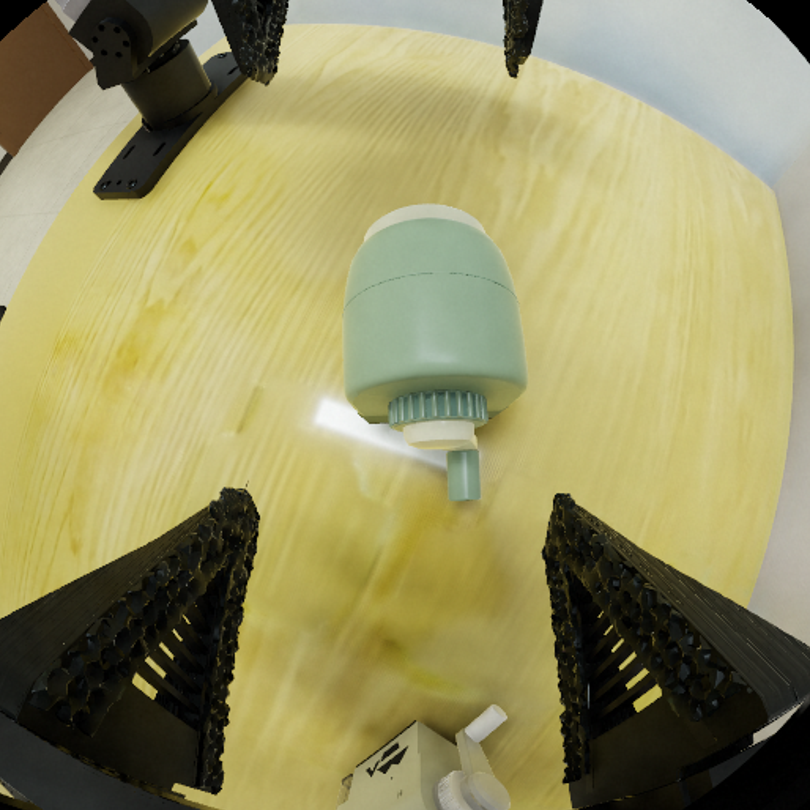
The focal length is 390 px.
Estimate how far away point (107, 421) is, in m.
0.186
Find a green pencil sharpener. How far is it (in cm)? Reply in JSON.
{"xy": [429, 287], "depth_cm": 10.2}
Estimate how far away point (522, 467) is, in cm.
17.4
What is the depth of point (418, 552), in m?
0.172
